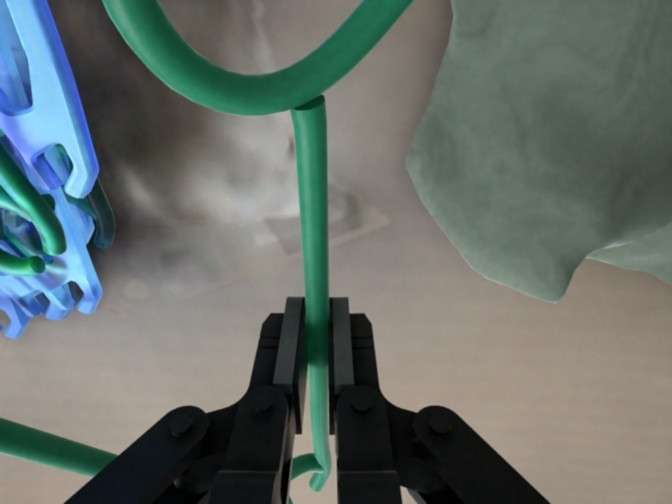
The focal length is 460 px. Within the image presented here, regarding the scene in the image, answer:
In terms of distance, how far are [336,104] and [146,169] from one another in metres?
0.10

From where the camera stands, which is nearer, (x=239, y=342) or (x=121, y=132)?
(x=121, y=132)

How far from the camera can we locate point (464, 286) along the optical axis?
291 millimetres

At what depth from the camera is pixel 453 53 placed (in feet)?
0.59

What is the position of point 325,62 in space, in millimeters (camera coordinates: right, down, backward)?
(-2, -36, -86)

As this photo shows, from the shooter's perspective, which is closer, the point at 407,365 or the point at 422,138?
the point at 422,138

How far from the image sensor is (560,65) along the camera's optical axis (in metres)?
0.17

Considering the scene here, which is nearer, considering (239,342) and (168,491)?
(168,491)

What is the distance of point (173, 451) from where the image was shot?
0.331ft

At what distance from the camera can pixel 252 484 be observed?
90 mm

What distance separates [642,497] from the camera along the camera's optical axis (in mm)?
460

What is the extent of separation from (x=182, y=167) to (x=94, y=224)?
0.06 m

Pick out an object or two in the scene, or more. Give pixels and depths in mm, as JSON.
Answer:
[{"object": "green plastic hanger", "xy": [149, 37], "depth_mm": 69}, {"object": "blue hanger", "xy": [36, 31], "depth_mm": 135}]

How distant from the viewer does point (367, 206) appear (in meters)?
0.25

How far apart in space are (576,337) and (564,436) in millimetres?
122

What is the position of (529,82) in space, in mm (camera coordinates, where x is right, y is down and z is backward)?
(75, -66, -176)

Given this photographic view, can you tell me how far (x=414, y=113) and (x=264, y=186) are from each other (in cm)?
8.3

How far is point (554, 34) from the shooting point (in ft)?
0.55
